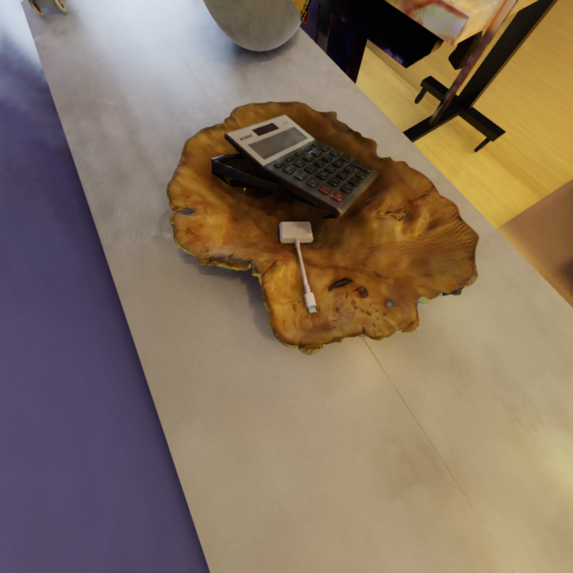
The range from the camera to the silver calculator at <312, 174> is 176 millimeters.
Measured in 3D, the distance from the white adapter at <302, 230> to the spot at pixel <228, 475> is 255 millimeters.
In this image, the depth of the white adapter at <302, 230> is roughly 205 millimeters.
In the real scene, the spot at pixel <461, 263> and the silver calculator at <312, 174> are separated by 164 millimeters, point to point.
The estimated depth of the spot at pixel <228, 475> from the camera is 167 millimeters.
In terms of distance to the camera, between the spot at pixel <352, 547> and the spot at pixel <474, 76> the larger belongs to the spot at pixel <474, 76>.
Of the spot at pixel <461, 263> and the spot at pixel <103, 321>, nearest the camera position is the spot at pixel <461, 263>.
